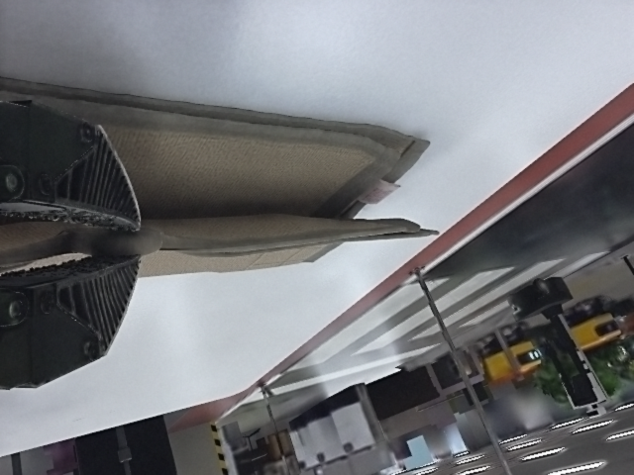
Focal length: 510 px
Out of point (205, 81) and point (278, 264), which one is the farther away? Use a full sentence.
Of point (205, 81) and point (278, 264), the camera is farther from point (278, 264).
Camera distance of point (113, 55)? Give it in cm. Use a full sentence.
Along the camera's viewing axis, point (113, 55) is 21 centimetres out.
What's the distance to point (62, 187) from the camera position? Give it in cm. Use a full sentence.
From the look of it, point (62, 187) is 14 centimetres from the camera.
